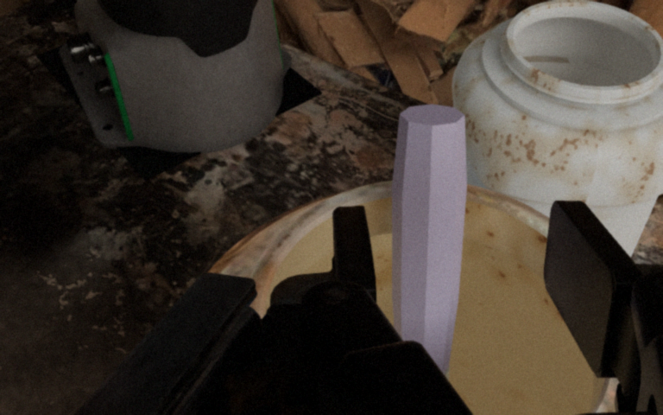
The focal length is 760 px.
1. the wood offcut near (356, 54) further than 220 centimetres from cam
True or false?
False
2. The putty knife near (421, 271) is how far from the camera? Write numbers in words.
Twenty-five centimetres
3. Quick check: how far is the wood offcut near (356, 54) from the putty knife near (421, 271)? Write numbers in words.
One hundred one centimetres
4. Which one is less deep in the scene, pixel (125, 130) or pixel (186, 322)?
Pixel (186, 322)
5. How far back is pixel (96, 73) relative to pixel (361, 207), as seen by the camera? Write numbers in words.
Forty-nine centimetres
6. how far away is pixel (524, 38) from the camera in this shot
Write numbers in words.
Forty-seven centimetres
